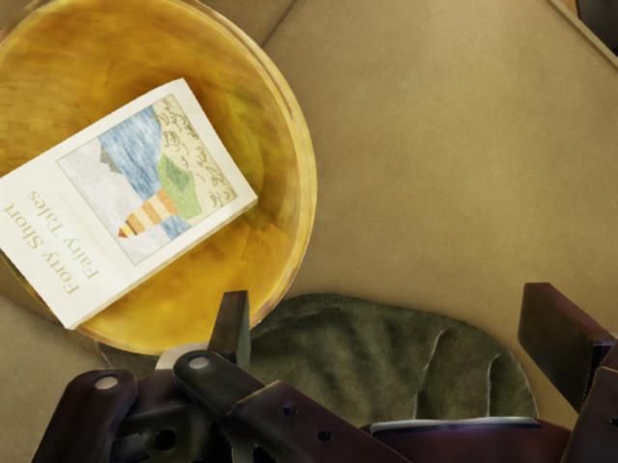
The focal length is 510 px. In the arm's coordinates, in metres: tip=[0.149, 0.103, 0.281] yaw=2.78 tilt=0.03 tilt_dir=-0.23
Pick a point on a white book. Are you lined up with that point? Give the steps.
White book: pixel (152, 169)
Going straight down, the gripper lands at: (324, 144)
Error right in the image ≈ -0.150 m
Error up in the image ≈ -0.012 m
Image right, in the arm's axes = (cos(yaw), sin(yaw)) = (cos(2.78), sin(2.78)) = (-0.935, 0.354)
Image up, in the arm's axes = (-sin(yaw), cos(yaw)) = (-0.354, -0.935)
Move = error right * image right + error up * image up = -0.150 * (-0.935, 0.354) + (-0.012) * (-0.354, -0.935) = (0.144, -0.042) m
New position = tip + move = (0.149, 0.103) + (0.144, -0.042) = (0.293, 0.061) m
Length of the move = sqrt(0.144^2 + (-0.042)^2) = 0.150 m
Lined up (within 0.02 m)? 0.150 >= 0.02, so no
